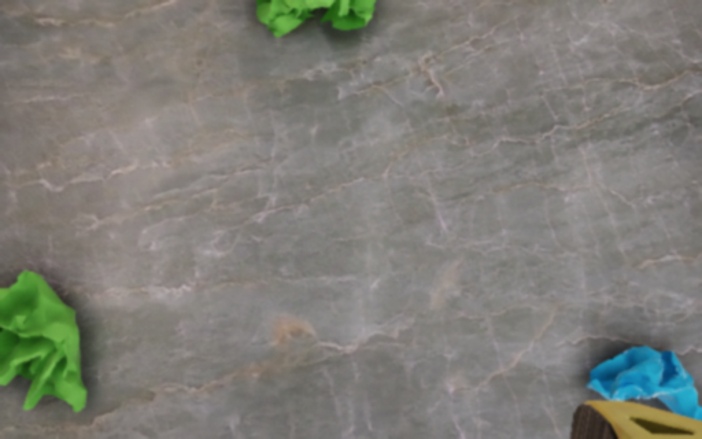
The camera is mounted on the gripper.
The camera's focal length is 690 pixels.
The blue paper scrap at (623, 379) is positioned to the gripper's right.
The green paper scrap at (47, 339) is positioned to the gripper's left.
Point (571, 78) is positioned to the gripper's right.
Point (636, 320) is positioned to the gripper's right.
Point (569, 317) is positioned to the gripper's right.
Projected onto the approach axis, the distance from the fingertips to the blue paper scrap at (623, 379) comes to fifteen centimetres.
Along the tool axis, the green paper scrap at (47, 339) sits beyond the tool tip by seventeen centimetres.
